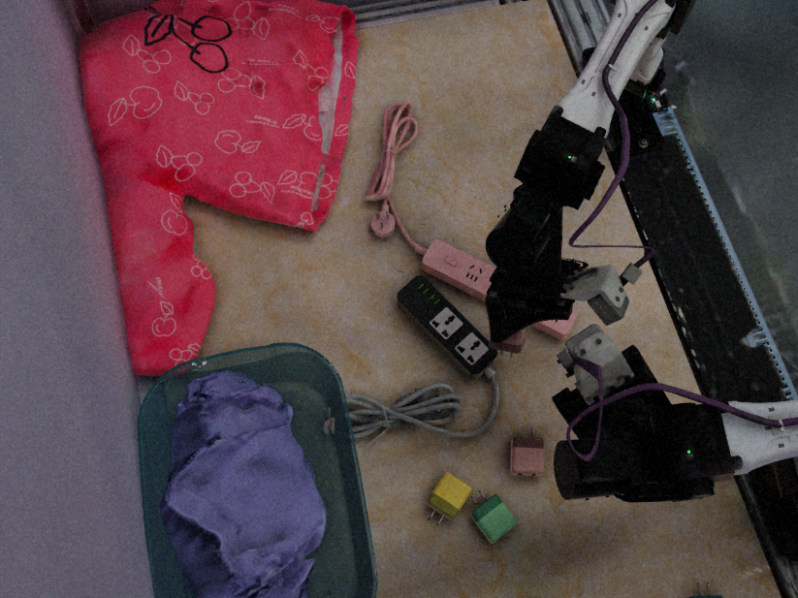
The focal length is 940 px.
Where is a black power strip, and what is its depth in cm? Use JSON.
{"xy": [473, 357], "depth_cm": 127.1}
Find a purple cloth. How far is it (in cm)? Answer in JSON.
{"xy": [252, 478], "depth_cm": 113.2}
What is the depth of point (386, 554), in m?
1.183
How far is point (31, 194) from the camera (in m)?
0.920
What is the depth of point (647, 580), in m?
1.203
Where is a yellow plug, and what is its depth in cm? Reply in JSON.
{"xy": [445, 493], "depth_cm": 119.6}
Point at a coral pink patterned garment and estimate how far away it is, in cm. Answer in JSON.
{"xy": [271, 157], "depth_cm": 135.7}
